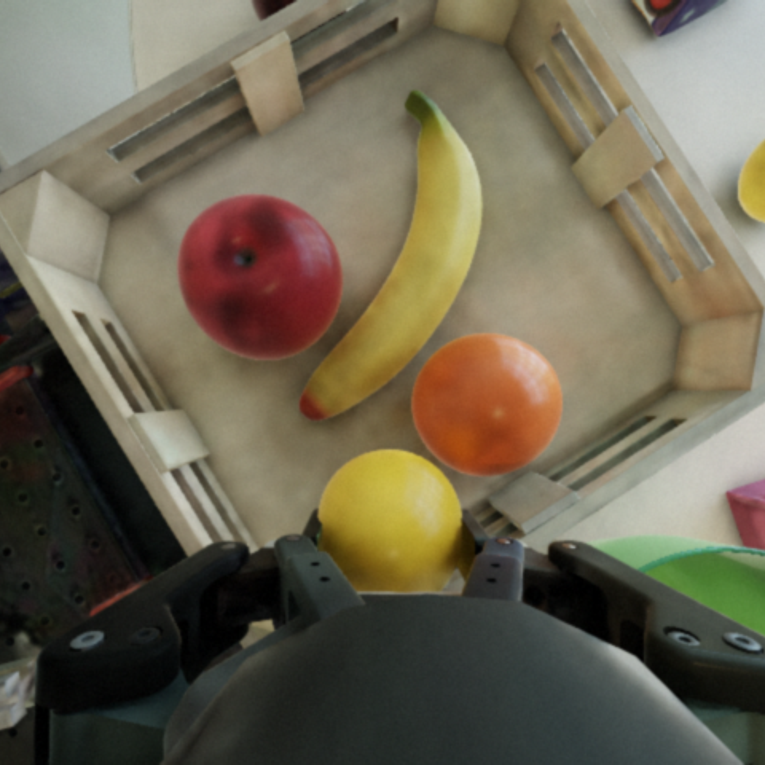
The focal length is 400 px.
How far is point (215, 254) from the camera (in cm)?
16.0
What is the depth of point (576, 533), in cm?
24.0
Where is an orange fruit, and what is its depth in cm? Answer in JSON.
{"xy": [464, 399], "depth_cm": 16.9}
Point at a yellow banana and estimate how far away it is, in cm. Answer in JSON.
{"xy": [451, 168], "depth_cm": 20.5}
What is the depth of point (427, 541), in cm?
13.8
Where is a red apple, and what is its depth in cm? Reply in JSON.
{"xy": [279, 289], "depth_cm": 16.2}
